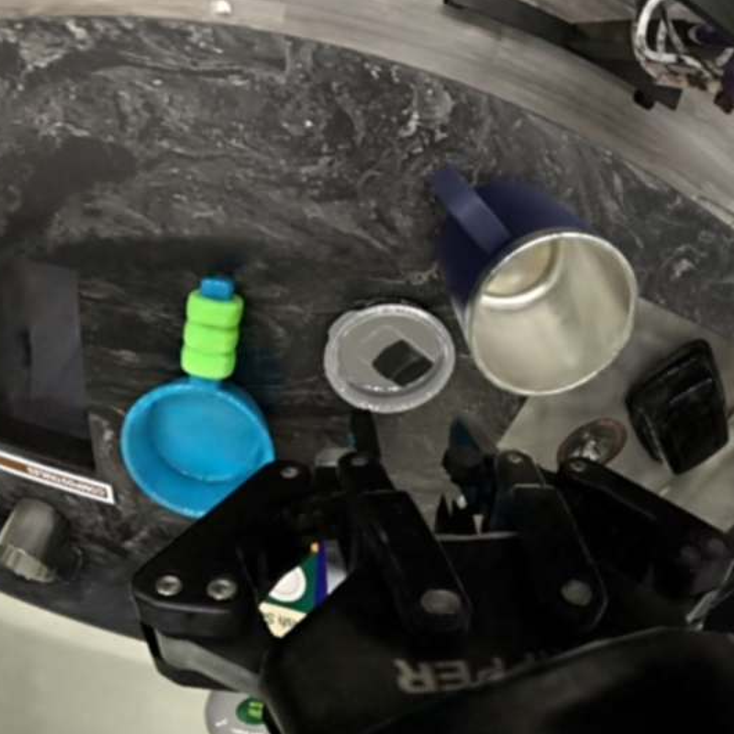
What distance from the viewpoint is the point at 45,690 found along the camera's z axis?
358mm

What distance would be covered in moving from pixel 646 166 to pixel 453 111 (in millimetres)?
1165

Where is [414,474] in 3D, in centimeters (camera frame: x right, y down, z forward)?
(4.5, 9.8, 42.0)

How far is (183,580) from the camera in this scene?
0.07 m

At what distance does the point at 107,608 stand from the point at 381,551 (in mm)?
564

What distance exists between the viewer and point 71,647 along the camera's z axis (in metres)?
0.41

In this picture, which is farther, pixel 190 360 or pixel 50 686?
pixel 50 686

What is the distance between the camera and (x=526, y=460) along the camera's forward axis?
0.416 feet

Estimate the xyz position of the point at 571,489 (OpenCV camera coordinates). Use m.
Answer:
(0.059, 0.035, 0.124)

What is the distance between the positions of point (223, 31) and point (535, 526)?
10.72 inches

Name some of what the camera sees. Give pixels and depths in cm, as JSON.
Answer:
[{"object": "gray cup", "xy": [27, 547], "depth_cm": 39.8}, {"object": "black plastic container", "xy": [694, 405], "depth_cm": 51.6}, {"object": "blue toy saucepan", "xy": [207, 450], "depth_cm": 36.5}, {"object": "clear lid", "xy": [398, 346], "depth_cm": 32.4}, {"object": "dark blue mug", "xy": [522, 338], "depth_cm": 27.2}]

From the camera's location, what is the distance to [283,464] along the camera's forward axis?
11.9 centimetres

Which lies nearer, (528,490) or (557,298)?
(528,490)

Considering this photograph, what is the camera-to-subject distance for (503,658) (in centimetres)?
6.4

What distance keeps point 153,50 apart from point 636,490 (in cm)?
30.5

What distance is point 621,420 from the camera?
0.60 metres

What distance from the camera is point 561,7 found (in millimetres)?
824

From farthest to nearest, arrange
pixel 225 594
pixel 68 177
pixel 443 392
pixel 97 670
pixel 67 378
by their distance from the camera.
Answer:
1. pixel 67 378
2. pixel 97 670
3. pixel 443 392
4. pixel 68 177
5. pixel 225 594
